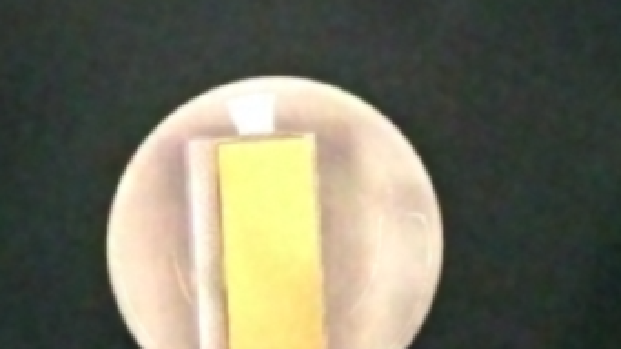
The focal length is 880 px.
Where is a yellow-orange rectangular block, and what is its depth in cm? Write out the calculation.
Location: (272, 204)
Endpoints: (222, 289), (320, 283)
Apparent size = √((320 - 222)² + (289 - 283)²) = 98 px
True size ≈ 2.5 cm
Depth = focal length · true size / apparent size = 880 · 2.5 / 98 = 22.4 cm
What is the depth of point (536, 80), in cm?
27.3
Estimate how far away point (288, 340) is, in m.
0.228
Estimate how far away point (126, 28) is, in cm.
26.6
